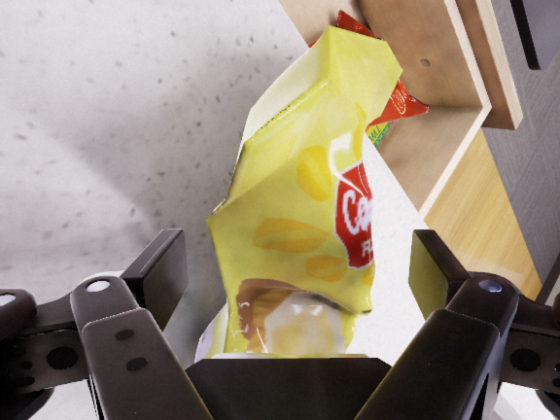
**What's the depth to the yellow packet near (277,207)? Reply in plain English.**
It's about 13.1 centimetres away.

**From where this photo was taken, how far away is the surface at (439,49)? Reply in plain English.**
I'd estimate 36.9 centimetres.

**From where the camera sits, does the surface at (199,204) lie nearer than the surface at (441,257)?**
no

